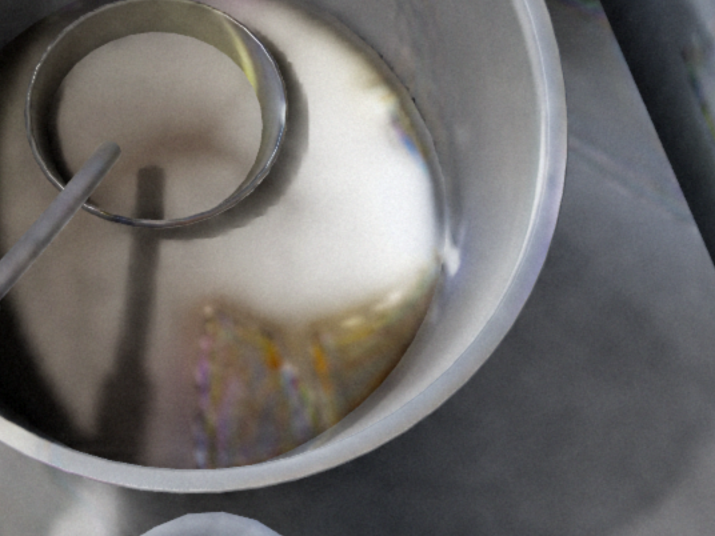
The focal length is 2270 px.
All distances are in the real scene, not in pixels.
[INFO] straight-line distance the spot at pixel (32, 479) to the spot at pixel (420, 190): 20.2 centimetres
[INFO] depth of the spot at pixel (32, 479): 93.5 centimetres
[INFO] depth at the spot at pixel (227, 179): 95.2 centimetres
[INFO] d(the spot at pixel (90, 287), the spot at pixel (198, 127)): 8.4 centimetres
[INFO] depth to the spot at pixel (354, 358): 93.7 centimetres
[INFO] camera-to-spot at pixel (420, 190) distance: 96.3 centimetres
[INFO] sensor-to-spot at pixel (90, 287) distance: 93.0 centimetres
